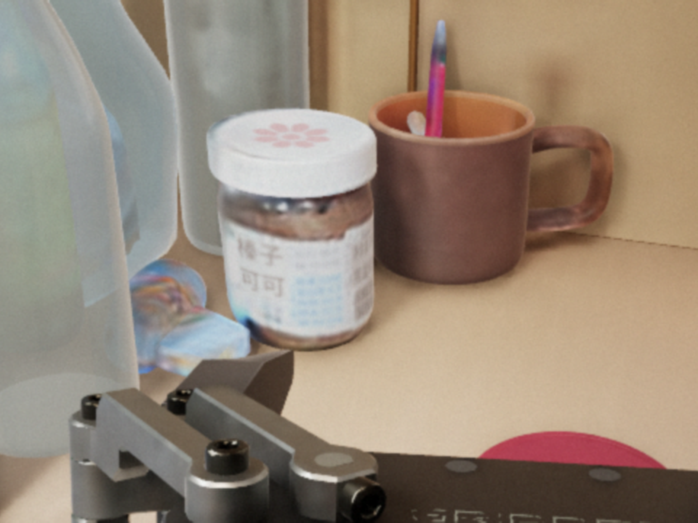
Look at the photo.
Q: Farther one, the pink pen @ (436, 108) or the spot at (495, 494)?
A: pink pen @ (436, 108)
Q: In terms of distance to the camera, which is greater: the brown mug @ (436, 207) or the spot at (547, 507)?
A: brown mug @ (436, 207)
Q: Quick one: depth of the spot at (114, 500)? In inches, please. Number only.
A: 6.4
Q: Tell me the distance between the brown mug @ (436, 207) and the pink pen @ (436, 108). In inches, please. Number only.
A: 2.9
